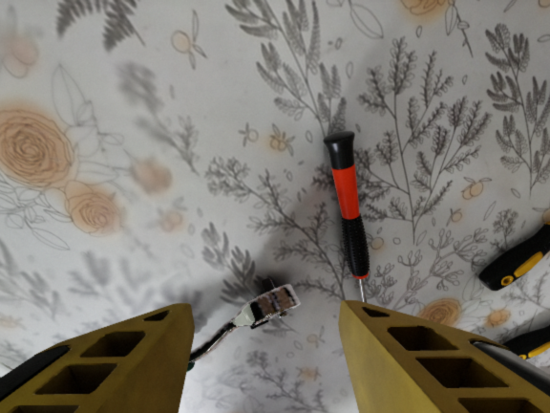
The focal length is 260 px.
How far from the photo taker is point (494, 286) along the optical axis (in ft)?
0.622

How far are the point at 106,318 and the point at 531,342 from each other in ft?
1.085

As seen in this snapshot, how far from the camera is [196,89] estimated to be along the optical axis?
0.398ft

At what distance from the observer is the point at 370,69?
0.133 m

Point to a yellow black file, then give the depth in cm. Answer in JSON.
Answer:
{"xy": [507, 269], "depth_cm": 18.7}

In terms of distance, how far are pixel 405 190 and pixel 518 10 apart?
0.325 feet

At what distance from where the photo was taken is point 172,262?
0.154 m

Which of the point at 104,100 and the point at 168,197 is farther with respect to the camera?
the point at 168,197

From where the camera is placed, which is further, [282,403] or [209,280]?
[282,403]

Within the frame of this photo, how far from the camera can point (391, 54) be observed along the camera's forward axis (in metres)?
0.132

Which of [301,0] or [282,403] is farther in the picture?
[282,403]

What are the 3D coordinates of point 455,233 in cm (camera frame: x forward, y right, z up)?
(18.4, 12.1, -1.9)

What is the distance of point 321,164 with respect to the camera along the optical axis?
14.7cm

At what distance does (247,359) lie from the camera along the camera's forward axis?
0.198m

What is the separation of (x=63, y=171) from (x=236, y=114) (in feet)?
0.305

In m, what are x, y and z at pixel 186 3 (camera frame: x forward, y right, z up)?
(0.108, -0.039, 0.087)

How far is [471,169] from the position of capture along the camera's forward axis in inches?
6.53

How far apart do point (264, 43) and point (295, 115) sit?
36mm
